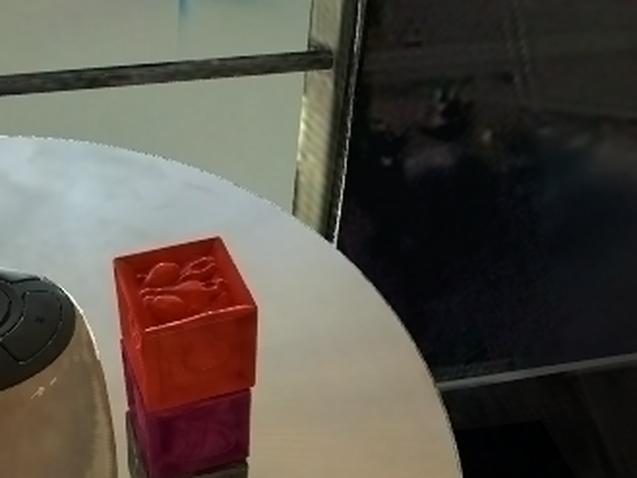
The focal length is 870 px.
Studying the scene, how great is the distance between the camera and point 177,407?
40.7cm

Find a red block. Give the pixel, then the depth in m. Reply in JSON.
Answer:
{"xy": [181, 298], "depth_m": 0.390}

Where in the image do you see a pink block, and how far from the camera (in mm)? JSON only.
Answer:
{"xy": [202, 426], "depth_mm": 426}

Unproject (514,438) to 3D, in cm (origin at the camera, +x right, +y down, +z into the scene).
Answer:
(45.4, 46.9, 210.8)

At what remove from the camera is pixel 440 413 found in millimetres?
775

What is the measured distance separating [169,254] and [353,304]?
47.4 cm

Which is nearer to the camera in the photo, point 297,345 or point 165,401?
point 165,401

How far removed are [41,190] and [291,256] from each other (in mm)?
300

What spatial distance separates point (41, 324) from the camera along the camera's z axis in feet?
0.774

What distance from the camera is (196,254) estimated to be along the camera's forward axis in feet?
1.363

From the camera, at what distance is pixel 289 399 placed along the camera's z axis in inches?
30.24

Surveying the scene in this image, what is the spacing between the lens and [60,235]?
0.909m

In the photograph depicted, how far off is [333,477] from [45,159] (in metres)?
0.537

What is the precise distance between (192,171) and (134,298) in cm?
64.7

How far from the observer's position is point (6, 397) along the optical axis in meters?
0.216

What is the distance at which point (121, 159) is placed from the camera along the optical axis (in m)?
1.025

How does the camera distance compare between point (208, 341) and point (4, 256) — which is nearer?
point (208, 341)

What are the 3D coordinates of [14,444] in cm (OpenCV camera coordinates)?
(-7.9, 5.3, 21.7)

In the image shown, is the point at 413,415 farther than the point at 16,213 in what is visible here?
No
